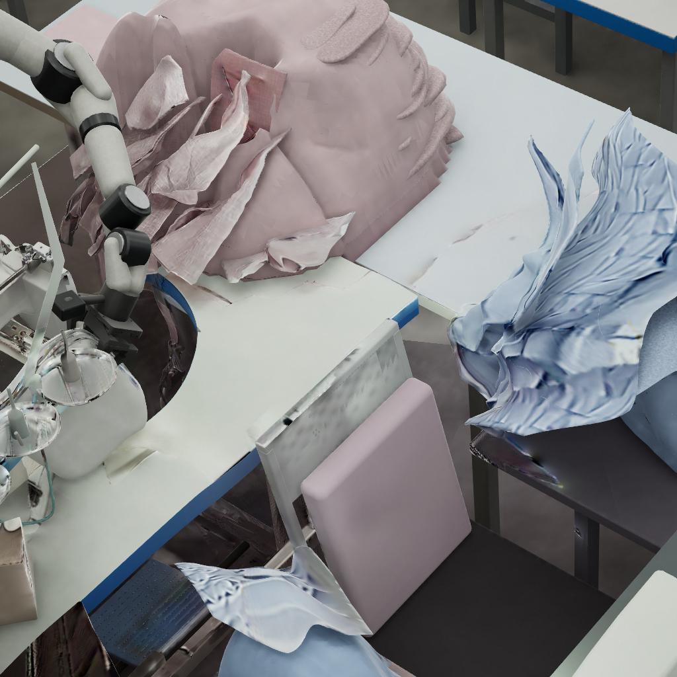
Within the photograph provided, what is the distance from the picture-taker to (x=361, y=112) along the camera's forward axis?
362.1 centimetres

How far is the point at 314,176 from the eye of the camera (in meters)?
3.62

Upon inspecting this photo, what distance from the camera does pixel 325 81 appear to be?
3580 mm

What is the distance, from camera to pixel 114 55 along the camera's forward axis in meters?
3.69

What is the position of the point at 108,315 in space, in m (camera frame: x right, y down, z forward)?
(-0.349, -0.035, 3.190)

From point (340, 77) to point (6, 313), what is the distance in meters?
0.71

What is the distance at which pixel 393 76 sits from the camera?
3.67m

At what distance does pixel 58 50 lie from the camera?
10.883ft

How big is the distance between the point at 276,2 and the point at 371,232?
1.420 feet

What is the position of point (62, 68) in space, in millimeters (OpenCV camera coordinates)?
(-432, -423, 3301)

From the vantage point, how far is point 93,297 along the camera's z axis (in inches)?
124.98

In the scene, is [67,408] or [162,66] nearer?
[67,408]

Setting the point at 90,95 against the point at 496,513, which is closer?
the point at 90,95

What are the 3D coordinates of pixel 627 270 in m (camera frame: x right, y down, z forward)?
(0.461, -0.109, 3.368)

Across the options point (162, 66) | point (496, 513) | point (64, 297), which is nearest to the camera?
point (64, 297)

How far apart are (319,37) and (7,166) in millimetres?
1613

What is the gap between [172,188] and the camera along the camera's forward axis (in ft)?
11.91

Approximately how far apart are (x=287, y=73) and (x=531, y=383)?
2.291ft

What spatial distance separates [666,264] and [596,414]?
29.7 centimetres

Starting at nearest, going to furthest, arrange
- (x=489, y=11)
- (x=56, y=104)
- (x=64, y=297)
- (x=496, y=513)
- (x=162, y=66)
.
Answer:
1. (x=64, y=297)
2. (x=56, y=104)
3. (x=162, y=66)
4. (x=496, y=513)
5. (x=489, y=11)

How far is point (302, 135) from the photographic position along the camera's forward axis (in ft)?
11.84

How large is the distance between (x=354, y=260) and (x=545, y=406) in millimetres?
580

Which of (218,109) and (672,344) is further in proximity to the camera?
(218,109)
